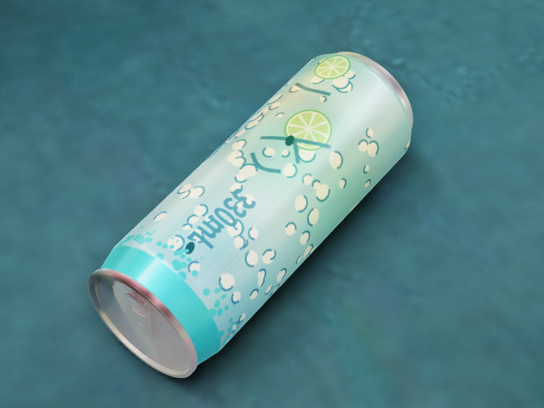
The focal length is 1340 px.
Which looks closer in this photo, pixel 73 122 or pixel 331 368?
pixel 331 368

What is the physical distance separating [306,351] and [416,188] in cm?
9.6

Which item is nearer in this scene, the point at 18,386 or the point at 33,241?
the point at 18,386

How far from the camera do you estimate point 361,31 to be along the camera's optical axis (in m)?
0.641

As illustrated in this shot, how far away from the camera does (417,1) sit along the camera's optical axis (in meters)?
0.653

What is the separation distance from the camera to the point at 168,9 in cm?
65.1

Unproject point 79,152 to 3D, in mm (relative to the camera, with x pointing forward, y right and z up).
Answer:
(597, -86, 23)

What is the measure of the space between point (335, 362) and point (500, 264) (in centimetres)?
8.4

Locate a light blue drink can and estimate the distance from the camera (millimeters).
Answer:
(328,129), 531 millimeters

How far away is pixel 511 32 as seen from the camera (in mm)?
640

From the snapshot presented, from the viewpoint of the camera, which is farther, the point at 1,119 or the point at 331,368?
the point at 1,119

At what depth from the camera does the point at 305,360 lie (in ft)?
1.739

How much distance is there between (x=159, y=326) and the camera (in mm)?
498

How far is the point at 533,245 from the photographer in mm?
563

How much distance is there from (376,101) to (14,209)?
0.163 metres

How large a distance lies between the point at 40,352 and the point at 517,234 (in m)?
0.205

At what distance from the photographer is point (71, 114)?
0.610m

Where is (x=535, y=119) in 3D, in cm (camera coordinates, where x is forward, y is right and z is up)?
(60.6, 12.0, 3.8)
